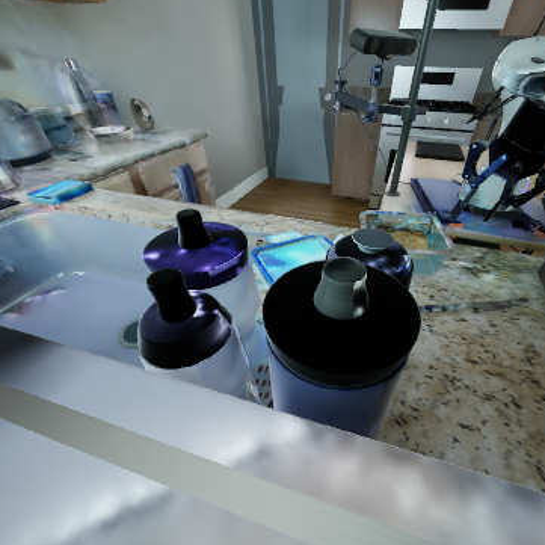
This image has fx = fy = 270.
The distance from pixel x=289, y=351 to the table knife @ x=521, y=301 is 52.6 centimetres.
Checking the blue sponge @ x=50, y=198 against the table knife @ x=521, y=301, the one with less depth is the table knife.
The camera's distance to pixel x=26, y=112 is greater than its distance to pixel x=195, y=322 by 102.4 centimetres.
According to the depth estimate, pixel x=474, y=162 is 42.5 centimetres from the camera.
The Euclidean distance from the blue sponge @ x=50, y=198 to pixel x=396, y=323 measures 98.6 centimetres.
